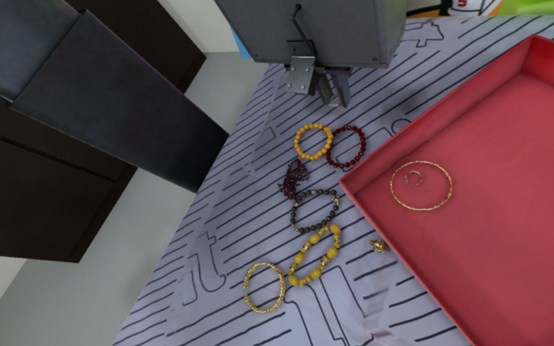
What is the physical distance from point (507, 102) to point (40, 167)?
156.6 centimetres

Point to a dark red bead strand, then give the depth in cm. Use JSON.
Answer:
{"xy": [292, 192], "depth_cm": 34.4}

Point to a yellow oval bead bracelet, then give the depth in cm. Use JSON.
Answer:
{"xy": [333, 251], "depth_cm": 29.1}

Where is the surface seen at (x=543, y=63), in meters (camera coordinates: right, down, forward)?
(0.280, -0.115, 0.261)

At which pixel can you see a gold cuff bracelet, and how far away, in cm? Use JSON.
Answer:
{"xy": [280, 276], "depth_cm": 30.7}

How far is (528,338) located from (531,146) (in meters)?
0.181

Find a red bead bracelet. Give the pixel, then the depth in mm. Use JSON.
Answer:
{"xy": [359, 130], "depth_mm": 345}

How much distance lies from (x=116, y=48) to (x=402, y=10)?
0.370 metres

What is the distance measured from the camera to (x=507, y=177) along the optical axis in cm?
25.3

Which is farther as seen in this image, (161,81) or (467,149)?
(161,81)

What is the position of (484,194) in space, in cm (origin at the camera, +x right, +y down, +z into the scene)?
(21.5, 2.2, 25.6)

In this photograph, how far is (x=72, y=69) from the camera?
0.318 metres

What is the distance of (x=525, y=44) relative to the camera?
0.255 meters

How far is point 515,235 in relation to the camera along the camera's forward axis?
0.763 ft

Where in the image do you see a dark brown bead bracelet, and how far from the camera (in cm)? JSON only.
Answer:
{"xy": [336, 197], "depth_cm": 31.8}

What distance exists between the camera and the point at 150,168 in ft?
1.451

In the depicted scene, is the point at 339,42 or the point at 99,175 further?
the point at 99,175

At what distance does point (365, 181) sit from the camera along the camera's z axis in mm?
306

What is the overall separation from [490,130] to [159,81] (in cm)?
46.9

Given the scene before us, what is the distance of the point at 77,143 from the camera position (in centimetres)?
117.9

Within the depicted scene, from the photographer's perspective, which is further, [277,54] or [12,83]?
[12,83]

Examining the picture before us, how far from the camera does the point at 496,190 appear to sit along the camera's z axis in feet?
0.828
